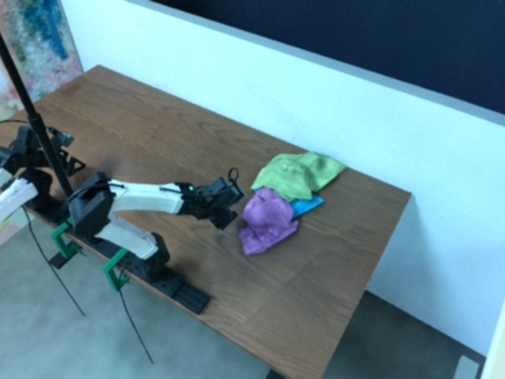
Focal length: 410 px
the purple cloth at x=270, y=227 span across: 0.14m
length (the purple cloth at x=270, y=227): 0.20m
